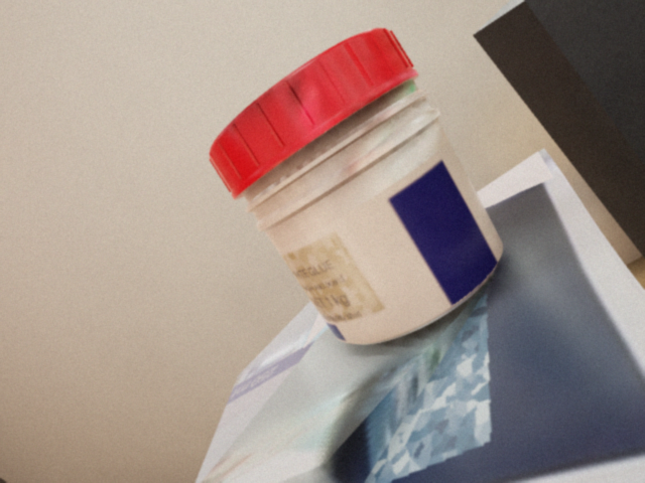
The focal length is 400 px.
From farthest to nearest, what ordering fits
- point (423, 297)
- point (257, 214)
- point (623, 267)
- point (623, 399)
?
point (257, 214)
point (423, 297)
point (623, 267)
point (623, 399)

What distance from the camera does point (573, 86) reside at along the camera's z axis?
1.184ft

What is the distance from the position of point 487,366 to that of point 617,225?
136.8cm

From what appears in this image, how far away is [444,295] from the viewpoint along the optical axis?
18.2 cm

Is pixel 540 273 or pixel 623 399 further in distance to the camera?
pixel 540 273

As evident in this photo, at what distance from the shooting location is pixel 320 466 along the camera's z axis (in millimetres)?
158

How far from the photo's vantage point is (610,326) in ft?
0.44

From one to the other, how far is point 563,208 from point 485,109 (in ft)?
3.56

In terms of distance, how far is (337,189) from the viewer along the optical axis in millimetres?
173

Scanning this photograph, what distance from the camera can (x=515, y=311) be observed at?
175mm

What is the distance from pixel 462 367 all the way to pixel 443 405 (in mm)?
19

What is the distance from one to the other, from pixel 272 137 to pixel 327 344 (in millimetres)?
143

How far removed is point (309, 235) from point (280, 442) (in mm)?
99

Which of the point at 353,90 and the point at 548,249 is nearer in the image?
the point at 353,90

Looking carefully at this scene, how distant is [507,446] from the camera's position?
0.13 m

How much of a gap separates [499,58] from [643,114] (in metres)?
0.16

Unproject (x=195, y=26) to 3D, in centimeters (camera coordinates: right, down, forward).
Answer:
(-39.4, -66.6, 122.9)

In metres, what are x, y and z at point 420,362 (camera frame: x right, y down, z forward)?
(0.045, 0.056, 0.183)

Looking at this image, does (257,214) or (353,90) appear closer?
(353,90)

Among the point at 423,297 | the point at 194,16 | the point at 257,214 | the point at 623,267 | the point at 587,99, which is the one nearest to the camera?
the point at 623,267

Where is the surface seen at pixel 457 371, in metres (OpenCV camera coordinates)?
(0.059, 0.057, 0.173)

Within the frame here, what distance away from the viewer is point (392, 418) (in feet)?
0.57

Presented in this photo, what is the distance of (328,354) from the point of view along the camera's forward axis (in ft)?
0.79
